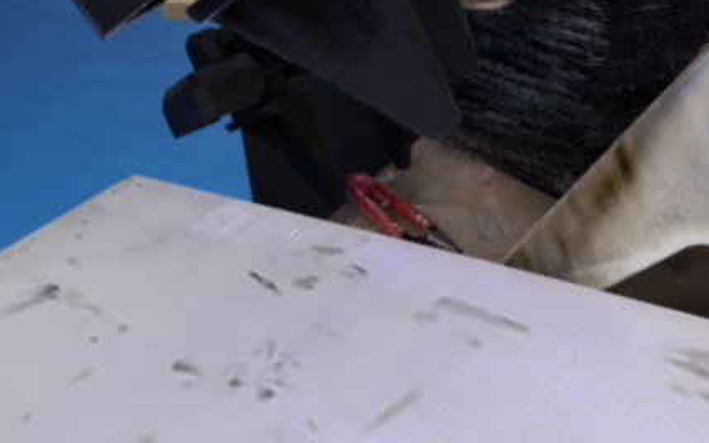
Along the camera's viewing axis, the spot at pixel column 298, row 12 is 20.6 centimeters out.
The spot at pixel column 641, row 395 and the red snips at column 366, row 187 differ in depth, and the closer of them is the spot at pixel column 641, row 395.
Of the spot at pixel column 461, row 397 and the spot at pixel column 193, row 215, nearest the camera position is the spot at pixel column 461, row 397.
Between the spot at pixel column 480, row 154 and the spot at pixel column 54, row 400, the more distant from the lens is the spot at pixel column 480, row 154.
